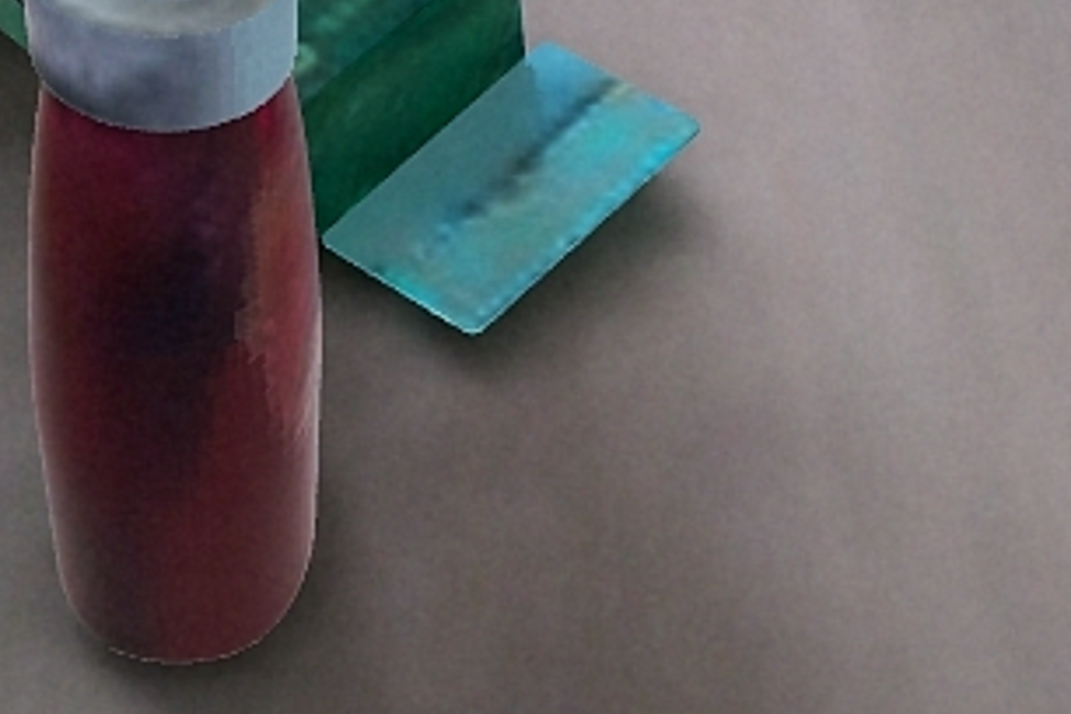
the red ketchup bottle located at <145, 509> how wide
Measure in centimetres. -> 4.9 cm
